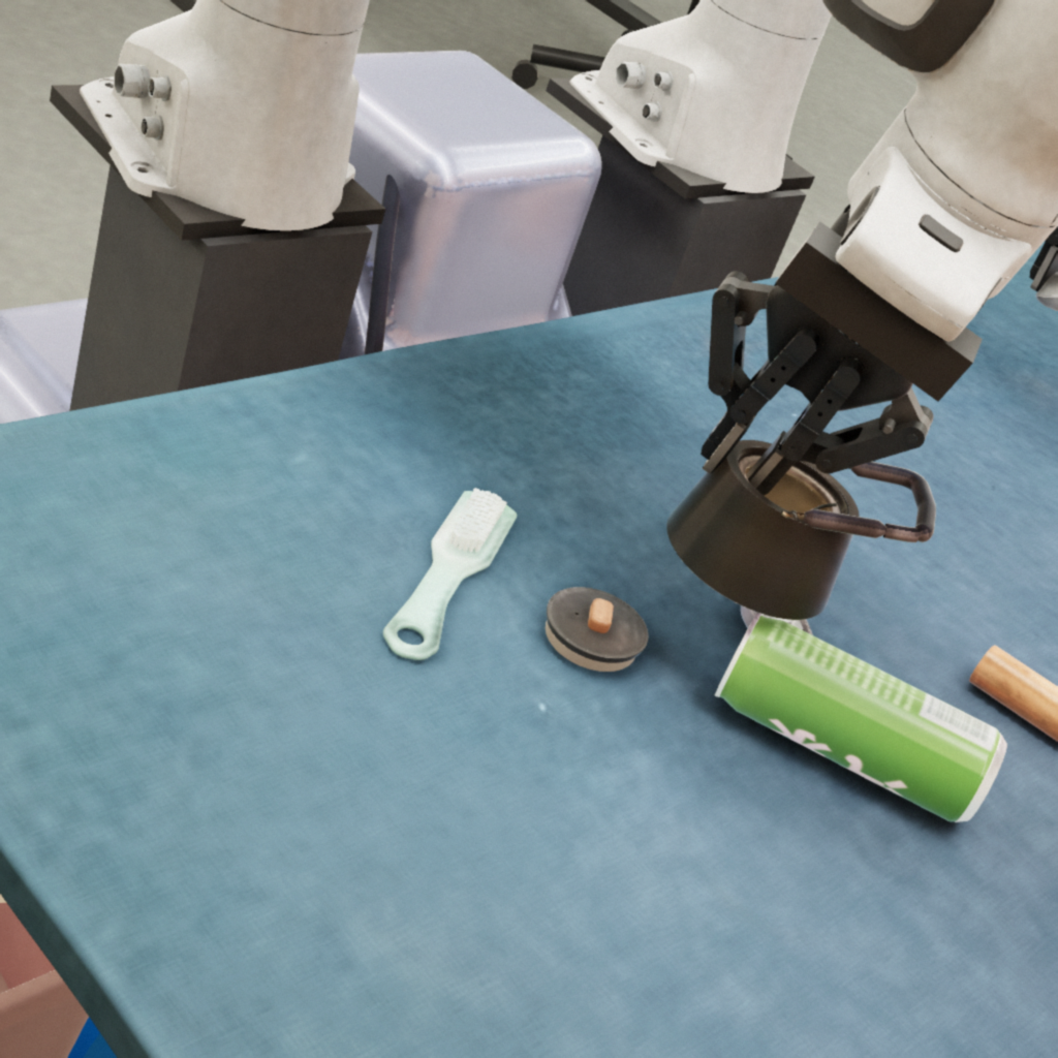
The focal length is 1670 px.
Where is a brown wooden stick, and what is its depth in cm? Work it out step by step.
Pixel: (992, 675)
Edge pixels: (1012, 710), (1037, 673)
Apparent span = sqrt((1037 - 1012)**2 + (710 - 673)**2) = 45 px
True span ~ 2.6 cm
Distance = focal length * true span / apparent span = 1670 * 2.6 / 45 = 96.5 cm
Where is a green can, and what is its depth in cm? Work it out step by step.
Pixel: (924, 753)
Edge pixels: (735, 652), (991, 784)
Apparent span = sqrt((991 - 735)**2 + (784 - 652)**2) = 288 px
True span ~ 14.6 cm
Distance = focal length * true span / apparent span = 1670 * 14.6 / 288 = 84.7 cm
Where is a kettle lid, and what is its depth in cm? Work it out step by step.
Pixel: (600, 619)
Edge pixels: (547, 606), (640, 652)
Apparent span = sqrt((640 - 547)**2 + (652 - 606)**2) = 104 px
True span ~ 5.6 cm
Distance = focal length * true span / apparent span = 1670 * 5.6 / 104 = 89.9 cm
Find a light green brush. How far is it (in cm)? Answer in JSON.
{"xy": [480, 528], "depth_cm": 94.7}
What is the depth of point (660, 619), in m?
0.953
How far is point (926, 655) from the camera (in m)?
1.004
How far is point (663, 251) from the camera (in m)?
1.509
